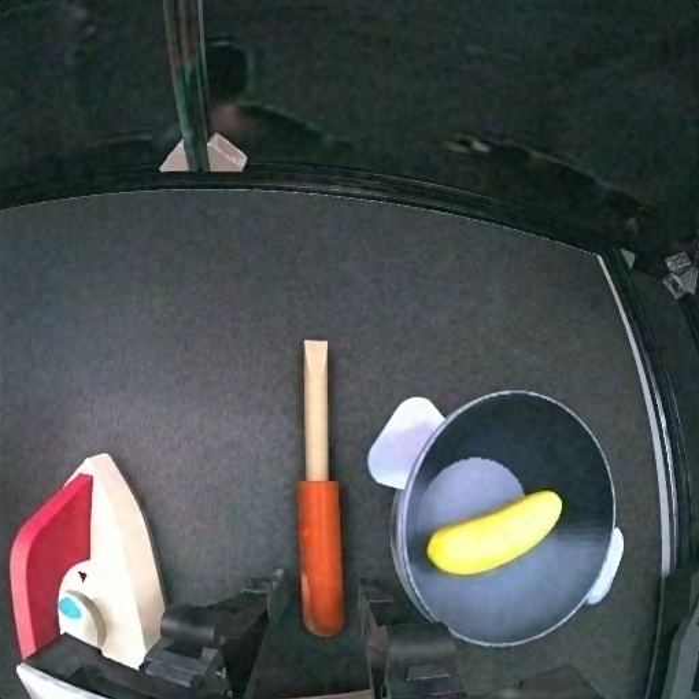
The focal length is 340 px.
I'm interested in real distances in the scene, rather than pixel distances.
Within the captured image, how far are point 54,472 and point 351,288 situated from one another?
0.750 ft

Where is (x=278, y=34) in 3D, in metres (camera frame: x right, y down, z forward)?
(-0.048, -0.213, 0.157)

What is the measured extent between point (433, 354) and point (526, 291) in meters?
0.112

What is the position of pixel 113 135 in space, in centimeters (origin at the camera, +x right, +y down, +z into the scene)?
(-21.1, -19.2, 21.0)

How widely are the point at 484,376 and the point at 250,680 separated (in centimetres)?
20.8

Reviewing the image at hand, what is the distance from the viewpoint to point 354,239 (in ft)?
0.809

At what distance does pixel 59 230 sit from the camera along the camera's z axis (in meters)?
0.218

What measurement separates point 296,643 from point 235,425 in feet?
0.406

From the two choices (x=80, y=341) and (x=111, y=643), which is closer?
(x=111, y=643)

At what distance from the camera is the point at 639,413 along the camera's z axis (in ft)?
0.707

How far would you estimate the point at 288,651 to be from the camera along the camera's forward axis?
123mm

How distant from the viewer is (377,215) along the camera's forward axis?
0.263 m

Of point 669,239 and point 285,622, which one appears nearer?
point 285,622

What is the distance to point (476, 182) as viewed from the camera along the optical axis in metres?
0.274

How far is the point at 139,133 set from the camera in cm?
21.5

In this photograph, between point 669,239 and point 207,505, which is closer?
point 207,505

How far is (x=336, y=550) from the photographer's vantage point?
0.454 ft
